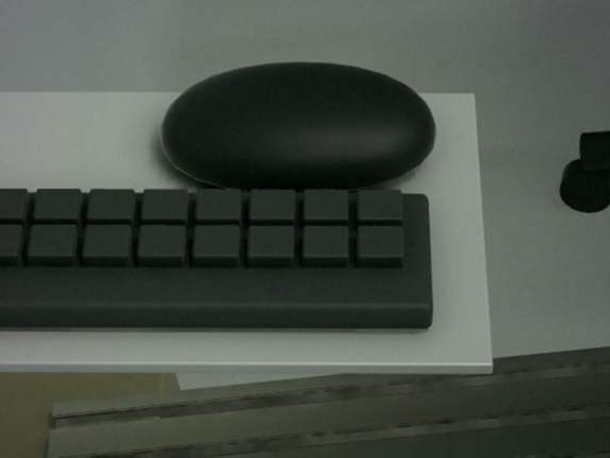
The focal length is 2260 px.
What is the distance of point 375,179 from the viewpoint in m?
0.819

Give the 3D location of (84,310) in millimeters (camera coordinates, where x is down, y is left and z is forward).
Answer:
(28, 75, 770)

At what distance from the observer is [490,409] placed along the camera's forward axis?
113.9 centimetres

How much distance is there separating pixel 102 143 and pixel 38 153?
0.024 metres

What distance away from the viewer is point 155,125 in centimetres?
85.7

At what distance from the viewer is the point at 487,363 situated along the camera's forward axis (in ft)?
2.510

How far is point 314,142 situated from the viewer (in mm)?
814

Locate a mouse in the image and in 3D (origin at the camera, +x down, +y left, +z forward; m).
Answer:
[244,144], at (-0.030, 0.022, 0.815)

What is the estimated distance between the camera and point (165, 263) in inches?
30.74

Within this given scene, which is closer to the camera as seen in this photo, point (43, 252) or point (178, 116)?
point (43, 252)

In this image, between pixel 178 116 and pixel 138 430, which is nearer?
pixel 178 116

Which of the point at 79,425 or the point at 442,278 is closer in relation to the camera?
the point at 442,278

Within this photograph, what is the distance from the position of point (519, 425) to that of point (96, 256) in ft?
1.356

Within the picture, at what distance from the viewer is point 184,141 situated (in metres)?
0.824

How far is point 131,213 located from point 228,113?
0.057 metres

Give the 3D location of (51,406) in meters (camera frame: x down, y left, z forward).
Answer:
(0.094, 0.135, 1.204)

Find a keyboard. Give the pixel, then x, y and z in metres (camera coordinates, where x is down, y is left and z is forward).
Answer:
[57,230], at (0.001, 0.086, 0.788)

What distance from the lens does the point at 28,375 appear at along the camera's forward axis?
48.18 inches

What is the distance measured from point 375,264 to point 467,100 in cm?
11.3
